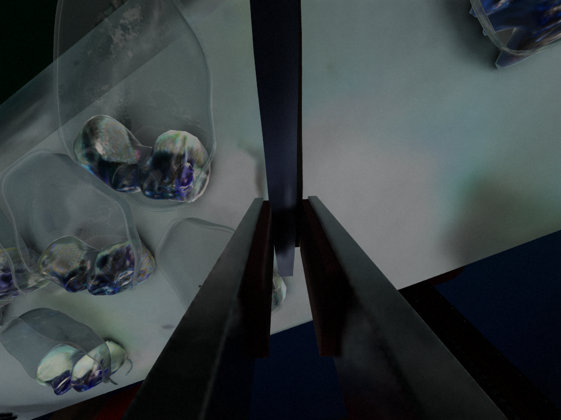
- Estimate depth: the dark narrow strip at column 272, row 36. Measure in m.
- Its depth is about 0.049 m.
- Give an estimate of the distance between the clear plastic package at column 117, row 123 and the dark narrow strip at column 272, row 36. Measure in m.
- About 0.158 m.
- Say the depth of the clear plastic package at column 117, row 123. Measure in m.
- Estimated at 0.143 m.
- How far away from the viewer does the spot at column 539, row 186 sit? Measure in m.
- It's 0.186 m away.
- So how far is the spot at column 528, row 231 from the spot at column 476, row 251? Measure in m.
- Just about 0.055 m.
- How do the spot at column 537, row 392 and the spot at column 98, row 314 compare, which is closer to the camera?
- The spot at column 98, row 314 is closest.
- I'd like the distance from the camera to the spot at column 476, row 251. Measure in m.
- Estimated at 0.215 m.
